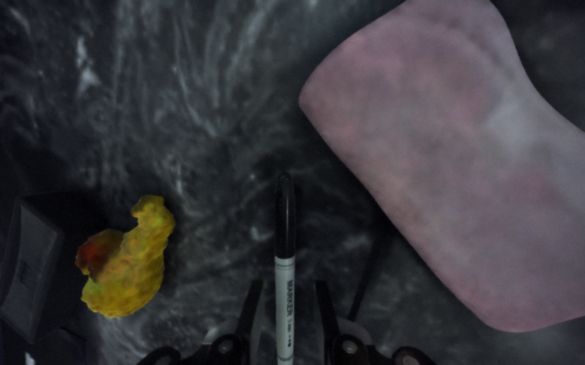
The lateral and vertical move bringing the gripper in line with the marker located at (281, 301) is 5 mm left and 9 mm down.
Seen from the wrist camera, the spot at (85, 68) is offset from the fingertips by 147 mm left.
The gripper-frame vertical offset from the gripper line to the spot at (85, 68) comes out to 140 mm up.
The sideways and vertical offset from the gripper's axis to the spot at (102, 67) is 131 mm left and 140 mm up.
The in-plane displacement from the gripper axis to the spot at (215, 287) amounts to 55 mm left and 18 mm down.
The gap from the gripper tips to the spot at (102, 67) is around 198 mm.
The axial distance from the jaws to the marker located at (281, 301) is 7 mm.
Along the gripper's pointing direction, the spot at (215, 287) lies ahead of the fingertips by 33 mm.
